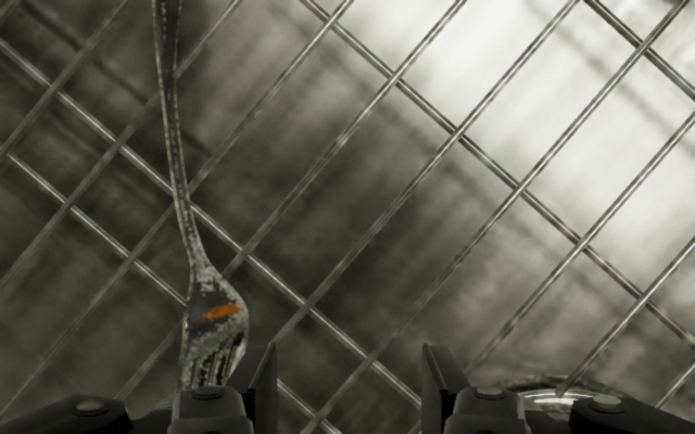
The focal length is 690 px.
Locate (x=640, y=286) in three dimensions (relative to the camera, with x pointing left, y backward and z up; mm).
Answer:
(-107, -251, -26)

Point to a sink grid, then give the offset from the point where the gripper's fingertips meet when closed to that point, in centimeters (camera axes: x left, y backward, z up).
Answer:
(367,110), offset (-0.6, -5.2, 7.4)

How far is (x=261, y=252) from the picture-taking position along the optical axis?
0.819ft

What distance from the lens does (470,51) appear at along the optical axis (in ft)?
0.80

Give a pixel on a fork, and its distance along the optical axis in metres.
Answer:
(222,323), 0.213 metres

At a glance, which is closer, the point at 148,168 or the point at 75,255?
the point at 148,168

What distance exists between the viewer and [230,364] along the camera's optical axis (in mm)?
223

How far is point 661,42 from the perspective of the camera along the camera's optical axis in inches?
9.54

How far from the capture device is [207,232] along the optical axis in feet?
0.82

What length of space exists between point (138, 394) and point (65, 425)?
0.503 feet

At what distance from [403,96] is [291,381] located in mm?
111

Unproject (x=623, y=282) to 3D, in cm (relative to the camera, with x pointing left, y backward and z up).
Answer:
(-9.0, -22.3, -2.1)

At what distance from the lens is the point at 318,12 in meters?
0.22

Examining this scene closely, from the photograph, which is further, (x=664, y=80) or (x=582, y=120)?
(x=664, y=80)

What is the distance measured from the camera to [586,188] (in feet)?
0.81

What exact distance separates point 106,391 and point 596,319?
0.18 m

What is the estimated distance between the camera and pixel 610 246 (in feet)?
0.82

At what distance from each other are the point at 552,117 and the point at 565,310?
0.07 metres
